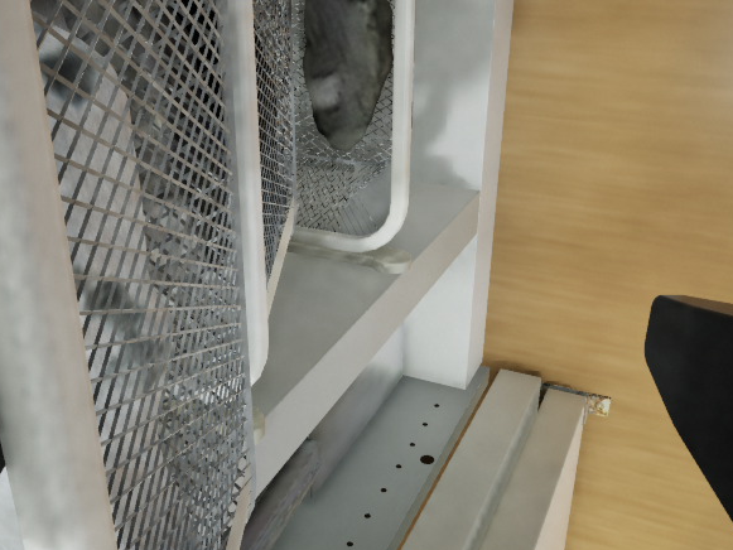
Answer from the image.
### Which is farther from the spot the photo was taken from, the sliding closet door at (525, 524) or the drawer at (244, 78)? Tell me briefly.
The sliding closet door.

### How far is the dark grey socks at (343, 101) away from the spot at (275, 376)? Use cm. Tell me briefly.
My estimate is 23.0 cm.

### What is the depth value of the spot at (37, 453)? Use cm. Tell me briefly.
It's roughly 9.8 cm from the lens.

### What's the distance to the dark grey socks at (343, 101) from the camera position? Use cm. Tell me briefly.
It's 55.4 cm away.

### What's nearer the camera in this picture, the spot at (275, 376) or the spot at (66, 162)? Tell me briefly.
Looks like the spot at (66, 162).

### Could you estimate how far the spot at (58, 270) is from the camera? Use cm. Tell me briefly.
Around 9.3 cm.

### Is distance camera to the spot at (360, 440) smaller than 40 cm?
no

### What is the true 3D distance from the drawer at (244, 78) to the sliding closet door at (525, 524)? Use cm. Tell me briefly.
Around 43.1 cm, point to point.

